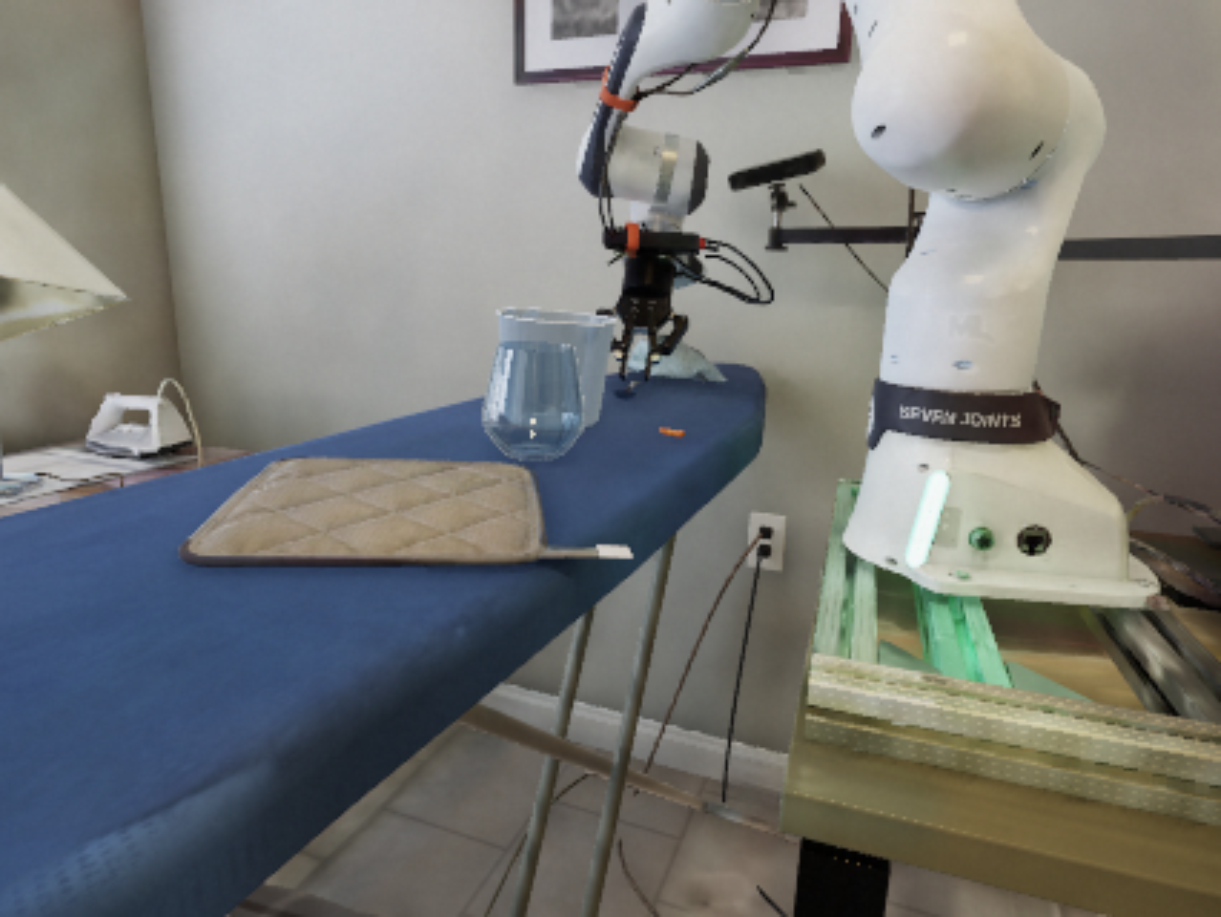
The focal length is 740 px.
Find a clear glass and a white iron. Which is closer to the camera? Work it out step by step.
Clear glass: pixel (520, 405), depth ≈ 63.2 cm
White iron: pixel (113, 434), depth ≈ 159.9 cm
Comparison: 63.2 < 159.9
Answer: clear glass
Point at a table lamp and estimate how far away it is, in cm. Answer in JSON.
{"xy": [1, 282], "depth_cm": 134.4}
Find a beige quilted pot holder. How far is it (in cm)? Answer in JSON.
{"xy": [402, 502], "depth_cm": 51.6}
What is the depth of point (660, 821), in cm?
150.2
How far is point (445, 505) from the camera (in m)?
0.51
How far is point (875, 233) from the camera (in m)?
1.19
